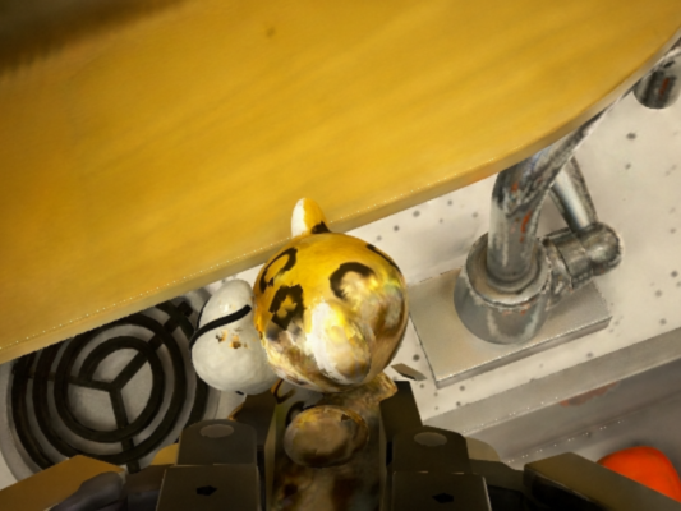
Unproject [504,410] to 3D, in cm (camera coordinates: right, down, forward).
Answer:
(7.9, 7.5, 43.6)

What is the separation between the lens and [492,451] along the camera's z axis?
14.6cm

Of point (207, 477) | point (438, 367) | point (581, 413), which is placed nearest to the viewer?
point (207, 477)

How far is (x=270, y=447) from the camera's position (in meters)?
0.151

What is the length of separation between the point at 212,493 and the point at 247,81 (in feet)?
0.490

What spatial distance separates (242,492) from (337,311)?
0.046m

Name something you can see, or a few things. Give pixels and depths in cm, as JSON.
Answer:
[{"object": "tap lever", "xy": [602, 244], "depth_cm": 40.2}, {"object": "leopard print plush toy", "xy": [340, 282], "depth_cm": 14.9}]

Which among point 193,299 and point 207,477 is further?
point 193,299

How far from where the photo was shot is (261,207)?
0.722 ft

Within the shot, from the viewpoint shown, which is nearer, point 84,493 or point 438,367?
point 84,493

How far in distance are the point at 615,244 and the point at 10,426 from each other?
310mm

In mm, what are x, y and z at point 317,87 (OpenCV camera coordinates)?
(-6, -43, 229)

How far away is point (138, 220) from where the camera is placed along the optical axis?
0.733 feet

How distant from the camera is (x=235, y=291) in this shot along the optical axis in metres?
0.155

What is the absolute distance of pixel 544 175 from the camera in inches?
11.52

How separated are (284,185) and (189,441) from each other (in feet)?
0.336

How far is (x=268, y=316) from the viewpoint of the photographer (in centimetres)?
15.3

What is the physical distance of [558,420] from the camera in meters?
0.462
